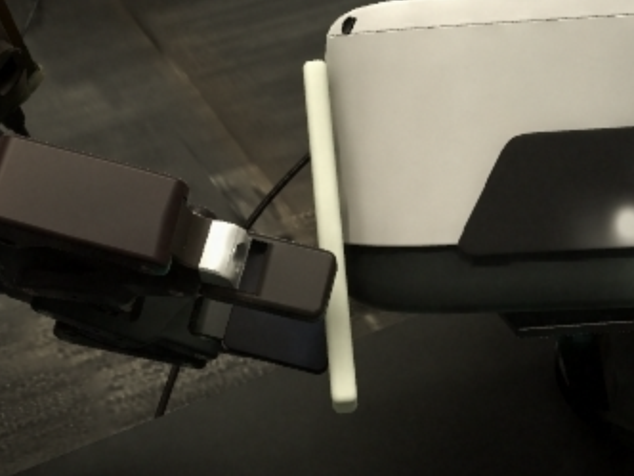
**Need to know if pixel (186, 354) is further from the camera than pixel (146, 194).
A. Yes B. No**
A. Yes

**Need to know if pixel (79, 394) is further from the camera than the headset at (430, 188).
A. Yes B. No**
A. Yes

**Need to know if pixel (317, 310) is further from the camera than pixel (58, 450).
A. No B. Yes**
A. No

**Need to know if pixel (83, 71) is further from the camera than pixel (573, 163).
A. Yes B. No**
A. Yes

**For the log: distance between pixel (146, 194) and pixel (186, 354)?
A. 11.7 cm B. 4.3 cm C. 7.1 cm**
A. 11.7 cm

